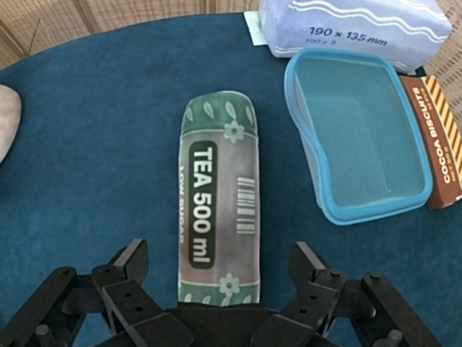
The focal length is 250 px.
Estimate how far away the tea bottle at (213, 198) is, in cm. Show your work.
True span ~ 5.4 cm
Endpoints: (179, 198), (258, 198)
Span in pixels = 258 - 179 = 79 px
Depth = focal length * true span / span in pixels = 250 * 5.4 / 79 = 17.1 cm
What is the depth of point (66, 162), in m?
0.23
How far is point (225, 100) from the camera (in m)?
0.17
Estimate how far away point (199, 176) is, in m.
0.17
